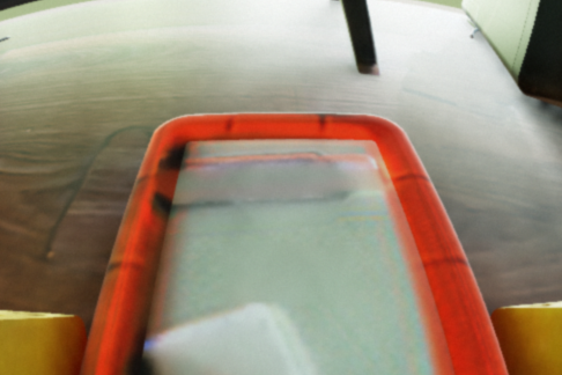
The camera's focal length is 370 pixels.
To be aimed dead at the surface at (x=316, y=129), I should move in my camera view up.
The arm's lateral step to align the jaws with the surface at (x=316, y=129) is one centimetre to the right.
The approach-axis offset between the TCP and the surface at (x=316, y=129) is four centimetres.
